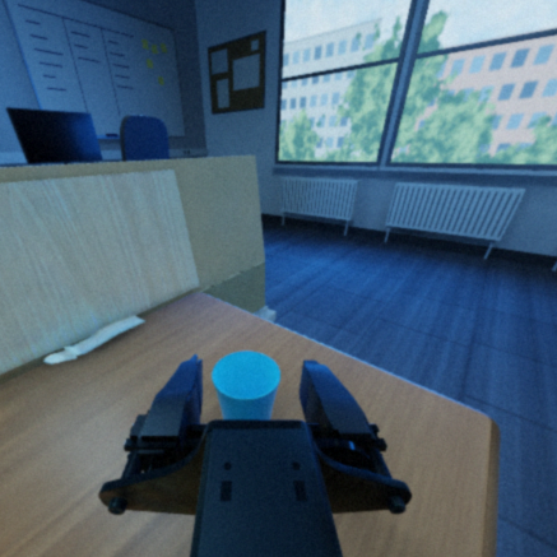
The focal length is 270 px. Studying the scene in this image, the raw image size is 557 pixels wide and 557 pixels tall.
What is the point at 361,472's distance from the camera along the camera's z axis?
7.8cm

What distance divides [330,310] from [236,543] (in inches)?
74.29

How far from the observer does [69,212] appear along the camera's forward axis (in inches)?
9.54

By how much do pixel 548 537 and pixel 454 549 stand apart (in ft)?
3.619

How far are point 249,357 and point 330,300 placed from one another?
6.190 feet

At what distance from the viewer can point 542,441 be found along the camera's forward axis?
105.5 cm

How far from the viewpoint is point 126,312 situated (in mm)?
291

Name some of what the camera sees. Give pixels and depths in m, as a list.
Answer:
- blue plastic cup [245, 399]: 0.139 m
- whitish flat strip [98, 338]: 0.255 m

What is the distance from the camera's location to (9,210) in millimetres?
205

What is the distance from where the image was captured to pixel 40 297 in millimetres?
221

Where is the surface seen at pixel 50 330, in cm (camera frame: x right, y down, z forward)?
(-22.5, 5.3, 22.7)

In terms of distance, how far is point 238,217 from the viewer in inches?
17.52

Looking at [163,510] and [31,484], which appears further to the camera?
[31,484]

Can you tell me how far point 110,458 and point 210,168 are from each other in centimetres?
35.8

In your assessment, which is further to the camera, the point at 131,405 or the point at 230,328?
the point at 230,328

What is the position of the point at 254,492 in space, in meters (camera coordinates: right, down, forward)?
(-0.006, 0.046, 0.049)

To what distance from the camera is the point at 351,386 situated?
0.742 feet

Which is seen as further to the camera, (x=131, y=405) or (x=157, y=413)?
(x=131, y=405)
